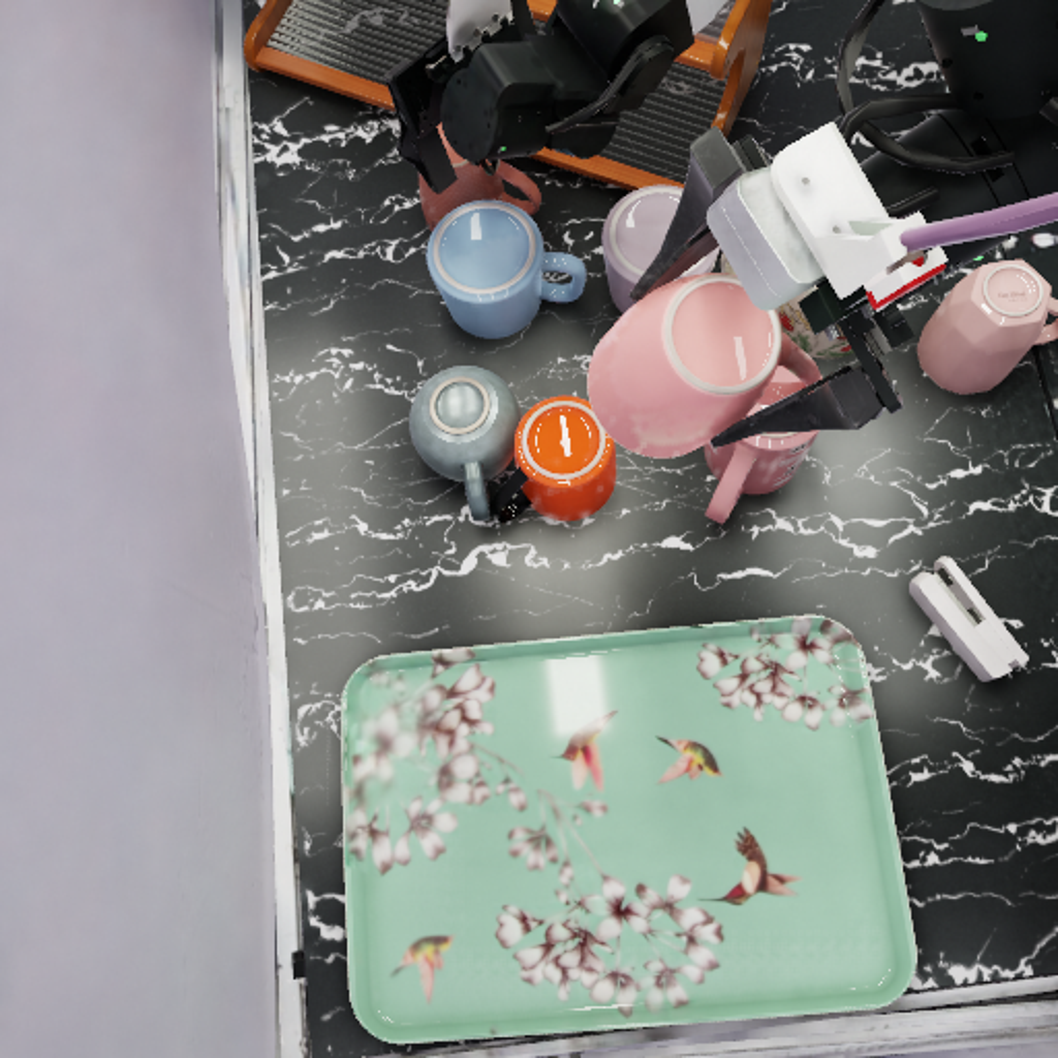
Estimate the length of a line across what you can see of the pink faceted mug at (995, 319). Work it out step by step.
True size ~ 12.6 cm
Edges: (926, 373), (1045, 281)
Apparent size = sqrt((1045 - 926)**2 + (373 - 281)**2) = 150 px
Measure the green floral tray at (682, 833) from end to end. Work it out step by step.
True size ~ 44.4 cm
Edges: (343, 853), (892, 807)
Apparent size = sqrt((892 - 343)**2 + (853 - 807)**2) = 551 px
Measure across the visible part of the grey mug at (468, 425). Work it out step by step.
True size ~ 10.0 cm
Edges: (429, 379), (504, 468)
Apparent size = sqrt((504 - 429)**2 + (468 - 379)**2) = 116 px
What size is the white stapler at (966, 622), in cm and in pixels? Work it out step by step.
True size ~ 9.9 cm
Edges: (928, 572), (1006, 673)
Apparent size = sqrt((1006 - 928)**2 + (673 - 572)**2) = 128 px
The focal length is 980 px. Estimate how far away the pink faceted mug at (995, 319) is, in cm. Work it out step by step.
Distance = focal length * true size / apparent size = 980 * 12.6 / 150 = 82.3 cm
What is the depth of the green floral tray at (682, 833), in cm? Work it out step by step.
Distance = focal length * true size / apparent size = 980 * 44.4 / 551 = 79.0 cm
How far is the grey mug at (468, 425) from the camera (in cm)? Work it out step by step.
Distance = focal length * true size / apparent size = 980 * 10.0 / 116 = 84.5 cm
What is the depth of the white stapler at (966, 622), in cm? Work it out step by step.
Distance = focal length * true size / apparent size = 980 * 9.9 / 128 = 75.8 cm
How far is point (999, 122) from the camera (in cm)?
35.7
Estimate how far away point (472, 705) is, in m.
0.833
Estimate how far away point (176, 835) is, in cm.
65.2
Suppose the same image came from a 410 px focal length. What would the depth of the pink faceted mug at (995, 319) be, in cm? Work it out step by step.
Distance = focal length * true size / apparent size = 410 * 12.6 / 150 = 34.4 cm
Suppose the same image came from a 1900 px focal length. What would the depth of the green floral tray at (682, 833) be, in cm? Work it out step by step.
Distance = focal length * true size / apparent size = 1900 * 44.4 / 551 = 153.1 cm
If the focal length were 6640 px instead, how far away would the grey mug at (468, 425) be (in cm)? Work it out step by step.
Distance = focal length * true size / apparent size = 6640 * 10.0 / 116 = 572.4 cm
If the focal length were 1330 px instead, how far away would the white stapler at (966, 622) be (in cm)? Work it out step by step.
Distance = focal length * true size / apparent size = 1330 * 9.9 / 128 = 102.9 cm
